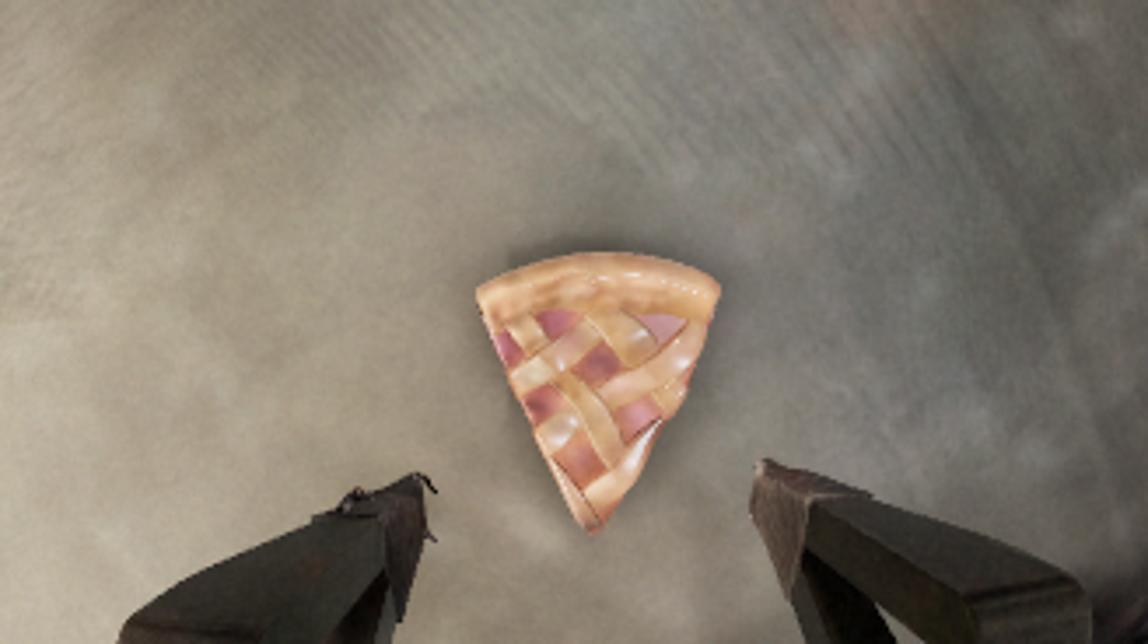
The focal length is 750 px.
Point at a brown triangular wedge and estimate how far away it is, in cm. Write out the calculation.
Location: (582, 362)
Endpoints: (525, 415), (706, 330)
Size in the image = sqrt((706 - 525)^2 + (415 - 330)^2) = 200 px
Actual size: about 4.8 cm
Distance = focal length * actual size / size in the image = 750 * 4.8 / 200 = 18.0 cm
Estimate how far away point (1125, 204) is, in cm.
17.4
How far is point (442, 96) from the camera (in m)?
0.164
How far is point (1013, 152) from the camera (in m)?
0.170
